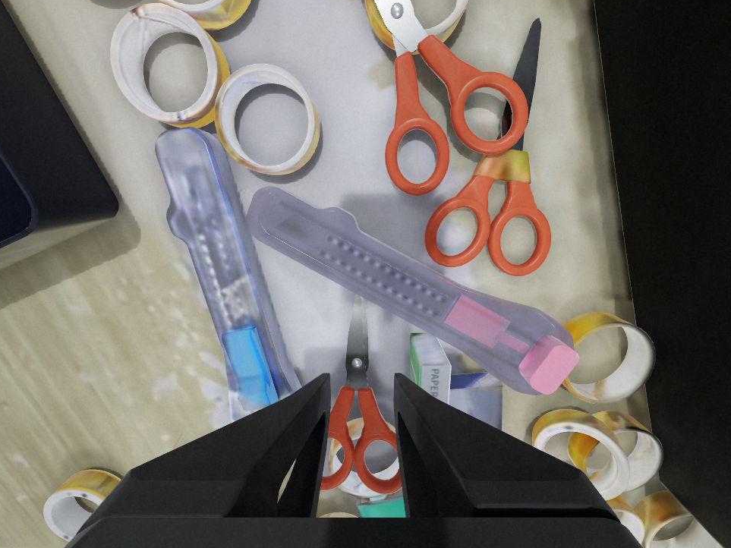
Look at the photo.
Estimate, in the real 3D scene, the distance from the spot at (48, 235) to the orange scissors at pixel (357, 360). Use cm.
12.2

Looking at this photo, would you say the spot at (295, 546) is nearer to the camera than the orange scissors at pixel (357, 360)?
yes

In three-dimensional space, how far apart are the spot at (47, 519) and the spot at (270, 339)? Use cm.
15.1

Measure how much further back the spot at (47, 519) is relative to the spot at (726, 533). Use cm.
2.8

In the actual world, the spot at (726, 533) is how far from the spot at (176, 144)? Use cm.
26.5

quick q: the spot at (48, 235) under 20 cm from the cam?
yes

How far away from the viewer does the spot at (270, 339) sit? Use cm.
13.0

